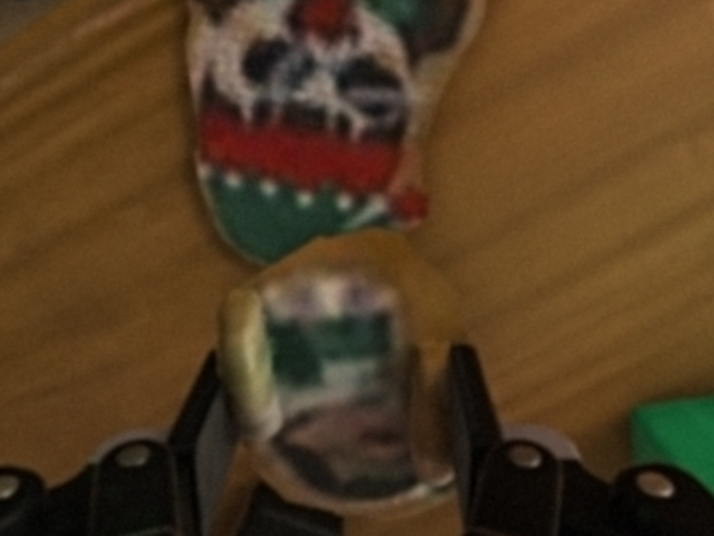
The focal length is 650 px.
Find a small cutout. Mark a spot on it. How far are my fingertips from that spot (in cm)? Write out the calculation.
Where the fingertips would meet: pixel (343, 376), depth ≈ 15.3 cm
Small cutout: pixel (357, 370), depth ≈ 14.8 cm
Ahead = object depth - fingertip depth = 14.8 - 15.3 = -0.5 cm
Right of the fingertips ≈ 0.3 cm
Down from the fingertips ≈ -0.2 cm
Straight-line distance = sqrt(ahead^2 + right^2 + down^2) = sqrt((-0.5)^2 + 0.3^2 + (-0.2)^2) = 0.6 cm
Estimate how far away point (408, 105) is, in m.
0.174
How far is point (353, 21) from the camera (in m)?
0.168
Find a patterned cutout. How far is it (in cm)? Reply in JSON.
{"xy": [370, 33], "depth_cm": 16.9}
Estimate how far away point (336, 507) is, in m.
0.161
